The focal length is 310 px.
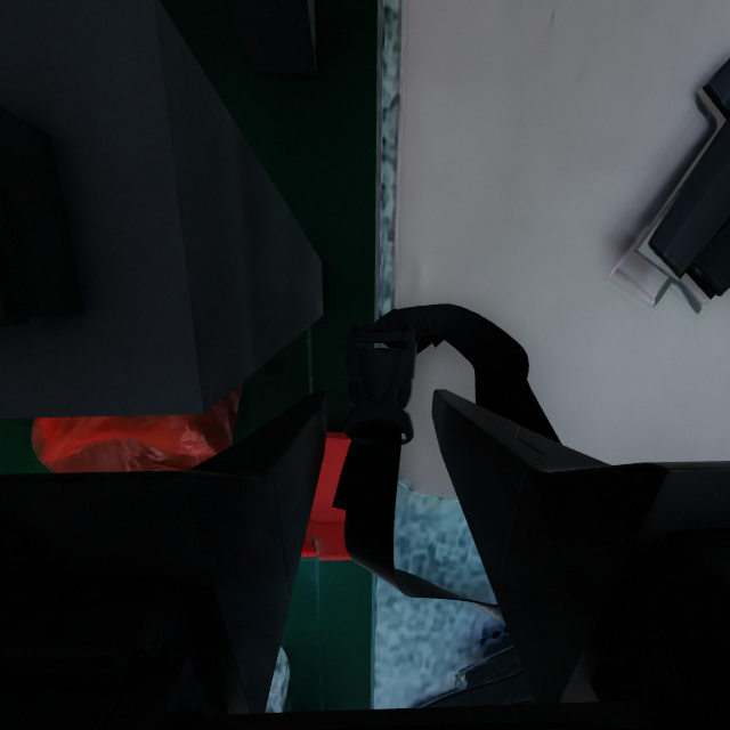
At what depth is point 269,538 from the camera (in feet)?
0.18

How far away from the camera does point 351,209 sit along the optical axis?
79.2 centimetres

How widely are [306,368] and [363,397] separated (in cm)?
78.2

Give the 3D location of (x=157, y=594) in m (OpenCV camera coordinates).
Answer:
(-0.024, 0.027, 0.036)

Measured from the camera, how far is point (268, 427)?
74 millimetres

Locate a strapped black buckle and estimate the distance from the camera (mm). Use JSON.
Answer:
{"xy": [373, 395], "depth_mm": 109}

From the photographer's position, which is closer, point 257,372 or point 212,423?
point 212,423

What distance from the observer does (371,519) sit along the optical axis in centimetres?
10.4

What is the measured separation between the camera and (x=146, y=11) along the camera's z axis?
0.316 feet

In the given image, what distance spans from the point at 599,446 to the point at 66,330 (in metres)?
0.22

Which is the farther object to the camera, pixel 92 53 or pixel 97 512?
pixel 92 53

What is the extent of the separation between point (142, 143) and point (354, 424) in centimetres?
12.1

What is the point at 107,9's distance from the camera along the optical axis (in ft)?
0.31

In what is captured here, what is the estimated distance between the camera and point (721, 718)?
30 millimetres

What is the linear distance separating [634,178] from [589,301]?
46 mm

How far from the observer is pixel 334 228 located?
0.80m

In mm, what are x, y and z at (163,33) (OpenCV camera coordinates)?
(-66, -109, 101)

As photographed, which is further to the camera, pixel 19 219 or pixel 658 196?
pixel 658 196
